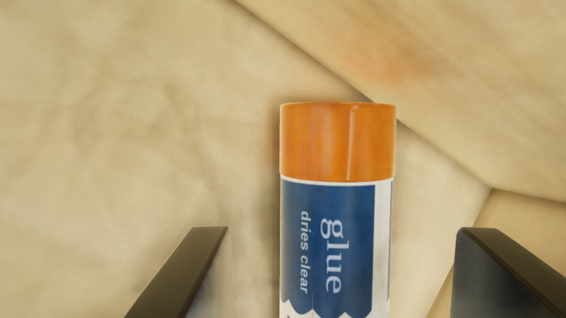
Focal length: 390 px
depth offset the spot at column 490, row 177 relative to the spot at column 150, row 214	2 cm
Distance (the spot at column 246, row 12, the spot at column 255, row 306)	8 cm
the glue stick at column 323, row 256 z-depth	8 cm
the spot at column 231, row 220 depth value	10 cm
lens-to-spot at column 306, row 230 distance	8 cm
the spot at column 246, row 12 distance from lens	10 cm
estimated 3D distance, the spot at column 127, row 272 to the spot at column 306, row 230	4 cm
